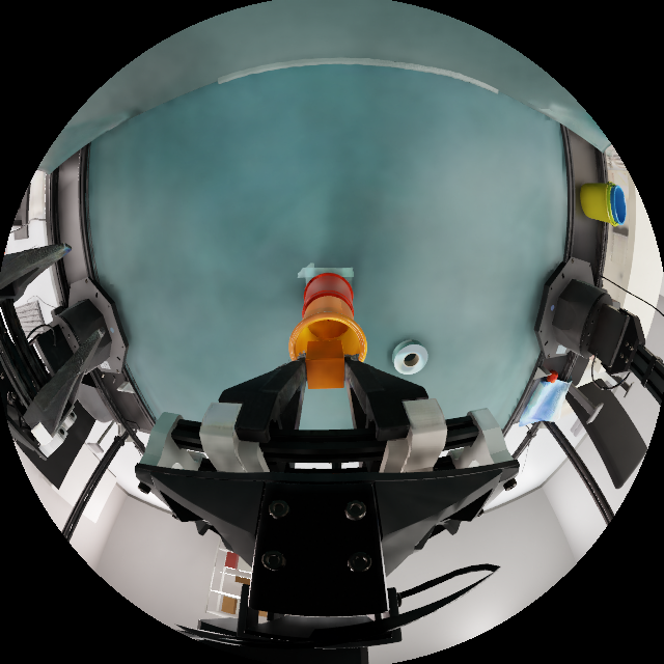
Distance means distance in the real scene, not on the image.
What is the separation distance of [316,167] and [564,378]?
0.68m

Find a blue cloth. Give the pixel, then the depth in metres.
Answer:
[553, 396], 0.375 metres

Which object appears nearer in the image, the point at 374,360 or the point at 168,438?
the point at 168,438

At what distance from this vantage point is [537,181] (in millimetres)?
203

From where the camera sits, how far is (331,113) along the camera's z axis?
0.19m

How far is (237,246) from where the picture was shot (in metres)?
0.26

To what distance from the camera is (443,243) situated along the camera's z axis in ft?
0.86

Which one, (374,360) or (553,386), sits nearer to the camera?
(374,360)

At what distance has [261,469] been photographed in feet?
0.24

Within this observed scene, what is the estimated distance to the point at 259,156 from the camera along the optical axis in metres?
0.21

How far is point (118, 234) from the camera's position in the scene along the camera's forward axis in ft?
0.78

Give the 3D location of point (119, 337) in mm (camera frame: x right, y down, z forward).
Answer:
(-379, 10, 293)

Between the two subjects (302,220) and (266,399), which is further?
(302,220)

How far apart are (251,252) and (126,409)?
1.809 ft

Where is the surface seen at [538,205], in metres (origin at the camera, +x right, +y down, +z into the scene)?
(0.325, -0.198, 0.222)

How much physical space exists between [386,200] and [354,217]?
0.147ft

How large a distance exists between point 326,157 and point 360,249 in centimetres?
12.2

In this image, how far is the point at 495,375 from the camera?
14.14 inches

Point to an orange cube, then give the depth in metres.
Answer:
(317, 365), 0.146 metres
